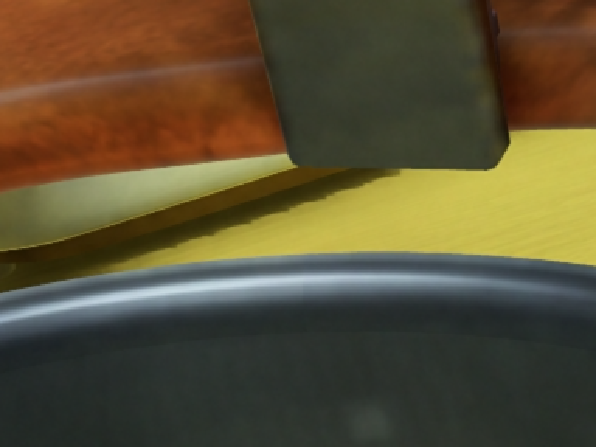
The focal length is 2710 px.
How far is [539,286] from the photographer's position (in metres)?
0.359

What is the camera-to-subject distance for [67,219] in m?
0.677

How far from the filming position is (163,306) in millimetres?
373

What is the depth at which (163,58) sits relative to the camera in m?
0.252

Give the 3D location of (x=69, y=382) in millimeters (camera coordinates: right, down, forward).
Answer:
(-32, 22, 375)

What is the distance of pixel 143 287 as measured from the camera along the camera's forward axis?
374 mm

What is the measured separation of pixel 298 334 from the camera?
372 millimetres

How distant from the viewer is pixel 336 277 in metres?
0.370

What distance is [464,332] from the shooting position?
0.365 m

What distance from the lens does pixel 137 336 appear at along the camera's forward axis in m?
0.374

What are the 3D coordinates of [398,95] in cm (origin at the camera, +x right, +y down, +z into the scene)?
(0.9, -1.1, 24.2)

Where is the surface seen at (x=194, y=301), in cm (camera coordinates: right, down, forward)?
(-1.4, 1.1, 37.3)
